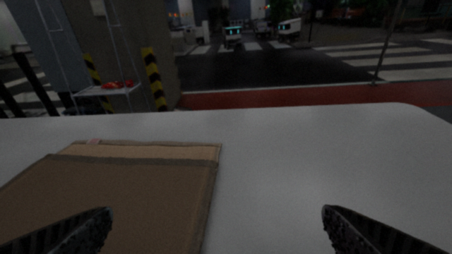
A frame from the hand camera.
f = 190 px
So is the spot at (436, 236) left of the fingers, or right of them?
right
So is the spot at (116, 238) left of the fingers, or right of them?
left
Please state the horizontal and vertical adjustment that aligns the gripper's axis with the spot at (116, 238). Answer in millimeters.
left by 120 millimeters / down by 130 millimeters
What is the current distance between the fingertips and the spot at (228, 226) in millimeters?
about 153 millimeters
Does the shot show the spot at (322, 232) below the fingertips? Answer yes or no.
yes
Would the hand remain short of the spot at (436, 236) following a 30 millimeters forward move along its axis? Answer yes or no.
yes
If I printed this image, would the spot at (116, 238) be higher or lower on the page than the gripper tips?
lower
